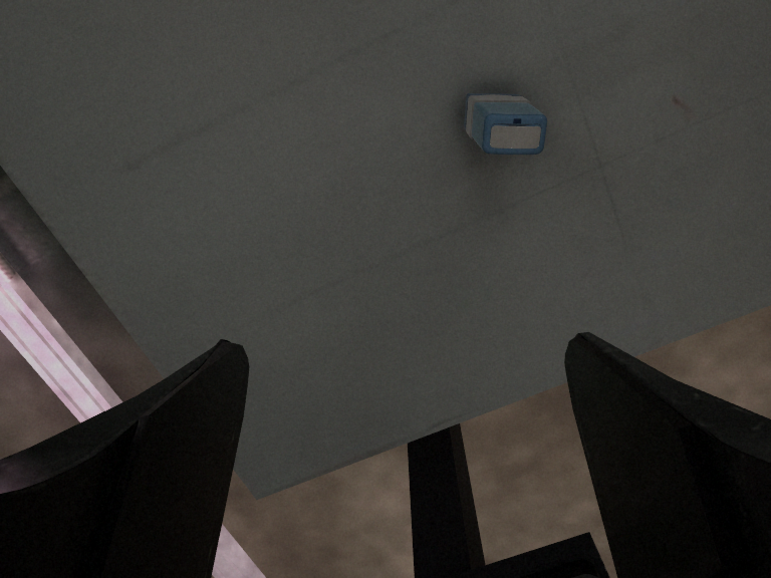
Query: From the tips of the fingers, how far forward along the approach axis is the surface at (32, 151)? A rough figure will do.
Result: Along the tool axis, the surface at (32, 151) sits beyond the tool tip by 13 centimeters.
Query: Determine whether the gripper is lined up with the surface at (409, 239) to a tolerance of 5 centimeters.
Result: No.
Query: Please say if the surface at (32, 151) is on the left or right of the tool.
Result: Relative to the gripper, the surface at (32, 151) is on the left.
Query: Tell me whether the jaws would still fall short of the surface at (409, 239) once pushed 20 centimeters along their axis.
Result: No.
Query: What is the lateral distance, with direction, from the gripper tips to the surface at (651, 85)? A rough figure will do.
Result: For the fingers to line up with the surface at (651, 85), the hand should shift 11 centimeters right.
